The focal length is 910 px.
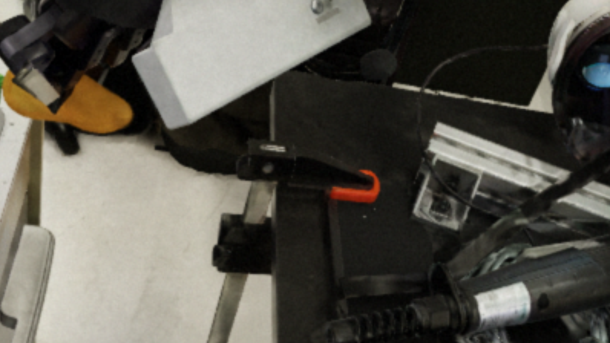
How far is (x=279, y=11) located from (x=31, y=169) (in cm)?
60.6

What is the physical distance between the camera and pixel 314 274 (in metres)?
0.650

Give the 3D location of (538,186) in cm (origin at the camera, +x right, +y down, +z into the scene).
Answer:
(18.1, 1.1, 69.4)

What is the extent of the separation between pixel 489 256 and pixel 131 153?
116.6cm

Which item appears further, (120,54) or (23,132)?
(23,132)

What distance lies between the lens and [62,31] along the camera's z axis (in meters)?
0.474

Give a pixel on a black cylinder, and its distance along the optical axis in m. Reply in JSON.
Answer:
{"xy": [589, 261], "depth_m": 0.622}

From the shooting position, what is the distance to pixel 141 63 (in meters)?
0.406

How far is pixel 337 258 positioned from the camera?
0.651m

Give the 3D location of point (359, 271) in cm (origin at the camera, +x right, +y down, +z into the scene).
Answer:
(3.9, 7.1, 64.5)

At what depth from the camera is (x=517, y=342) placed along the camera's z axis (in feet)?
2.057

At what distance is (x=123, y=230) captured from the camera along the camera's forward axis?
1587mm

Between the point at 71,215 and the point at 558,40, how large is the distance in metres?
1.053

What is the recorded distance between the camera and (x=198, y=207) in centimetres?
166.2

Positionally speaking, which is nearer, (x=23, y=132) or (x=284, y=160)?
(x=284, y=160)

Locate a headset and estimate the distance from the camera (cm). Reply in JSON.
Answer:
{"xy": [601, 60], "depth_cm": 76.7}

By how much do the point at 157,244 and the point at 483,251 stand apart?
1.025 meters

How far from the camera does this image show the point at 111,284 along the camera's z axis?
4.916ft
